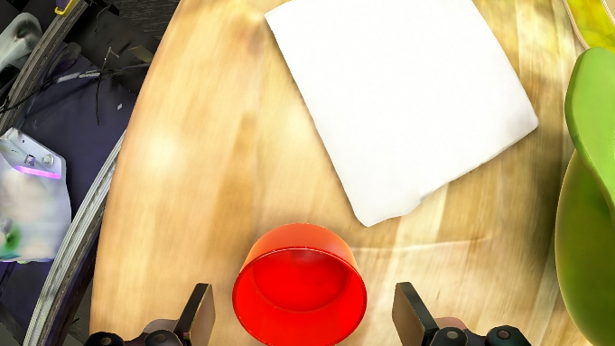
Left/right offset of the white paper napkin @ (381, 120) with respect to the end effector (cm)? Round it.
Probably 5 centimeters right.

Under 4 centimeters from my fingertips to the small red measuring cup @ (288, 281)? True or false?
True

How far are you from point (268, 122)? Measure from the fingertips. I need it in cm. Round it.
Looks like 10 centimeters.

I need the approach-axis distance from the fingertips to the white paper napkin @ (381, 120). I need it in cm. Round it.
5 centimeters forward.

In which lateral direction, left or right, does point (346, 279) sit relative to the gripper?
Hmm, right.

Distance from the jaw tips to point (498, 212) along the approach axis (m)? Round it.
That'd be 0.04 meters.

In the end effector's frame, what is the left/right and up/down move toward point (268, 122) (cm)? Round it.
You'd move 2 centimeters left and 8 centimeters up.

